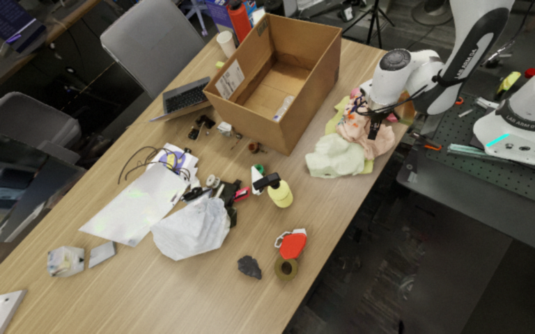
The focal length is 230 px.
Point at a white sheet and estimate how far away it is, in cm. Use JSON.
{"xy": [135, 222], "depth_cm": 96.5}
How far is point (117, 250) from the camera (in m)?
0.987
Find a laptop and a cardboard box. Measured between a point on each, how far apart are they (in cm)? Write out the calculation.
Laptop: pixel (175, 107), depth ≈ 123.3 cm
Cardboard box: pixel (272, 61), depth ≈ 116.7 cm
Gap across the image ≈ 56.8 cm
Depth gap = 123.3 - 116.7 = 6.6 cm
Straight-line distance = sqrt(gap across the image^2 + depth gap^2) = sqrt(56.8^2 + 6.6^2) = 57.2 cm
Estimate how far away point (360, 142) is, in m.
0.898
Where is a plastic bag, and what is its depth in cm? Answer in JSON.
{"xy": [180, 232], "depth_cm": 72.4}
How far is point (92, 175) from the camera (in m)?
1.188
